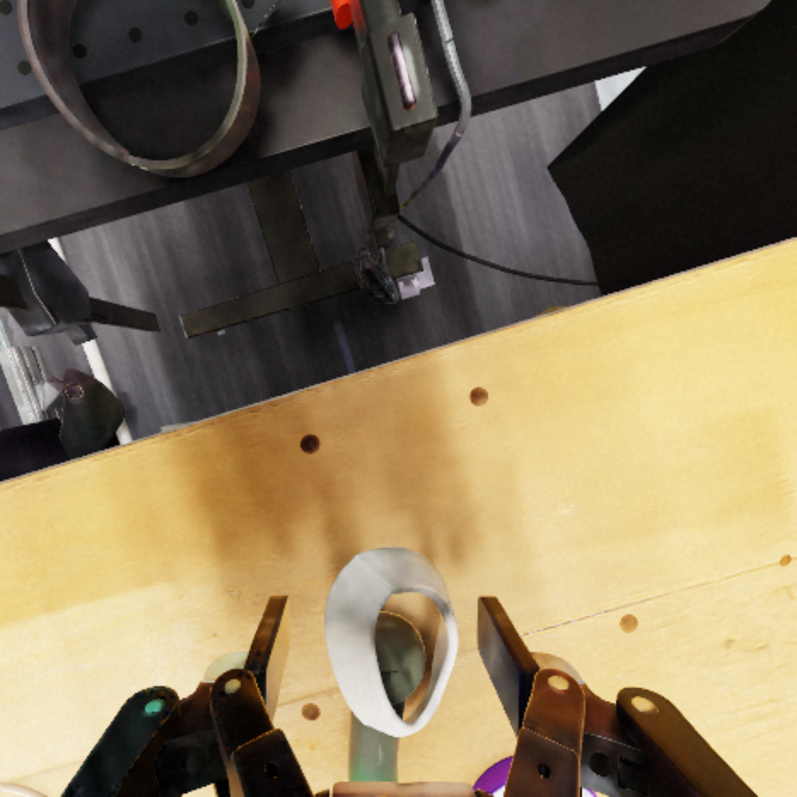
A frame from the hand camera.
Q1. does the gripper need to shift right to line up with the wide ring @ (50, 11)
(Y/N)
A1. N

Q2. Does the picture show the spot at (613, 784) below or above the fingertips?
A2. below

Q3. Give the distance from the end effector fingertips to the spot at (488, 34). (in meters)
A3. 0.257 m

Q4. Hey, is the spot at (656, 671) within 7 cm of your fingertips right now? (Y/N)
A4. N

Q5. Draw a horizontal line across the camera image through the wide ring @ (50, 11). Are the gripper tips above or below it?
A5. below

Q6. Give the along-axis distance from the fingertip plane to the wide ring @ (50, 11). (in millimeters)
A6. 11 mm

